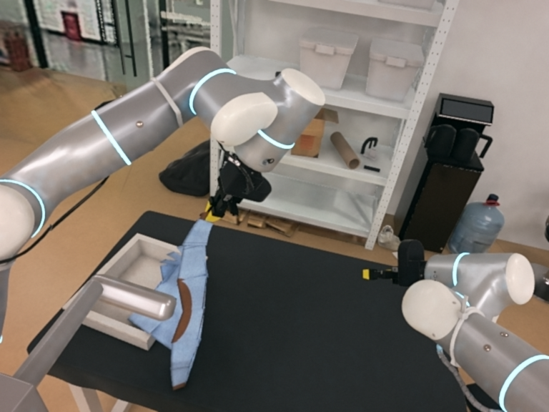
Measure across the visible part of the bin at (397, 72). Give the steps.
Real size ≈ 24.9 cm
Edges: (369, 66), (416, 74)
Size in the image = √((416 − 369)² + (74 − 66)²) = 48 px
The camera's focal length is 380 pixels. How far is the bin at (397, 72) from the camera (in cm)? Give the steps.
Depth = focal length × real size / size in the image = 380 × 24.9 / 48 = 197.1 cm
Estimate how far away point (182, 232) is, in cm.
149.5
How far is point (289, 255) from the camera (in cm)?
145.0
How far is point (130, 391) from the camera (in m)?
1.022
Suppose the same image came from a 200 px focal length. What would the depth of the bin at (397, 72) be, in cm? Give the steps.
Depth = focal length × real size / size in the image = 200 × 24.9 / 48 = 103.8 cm
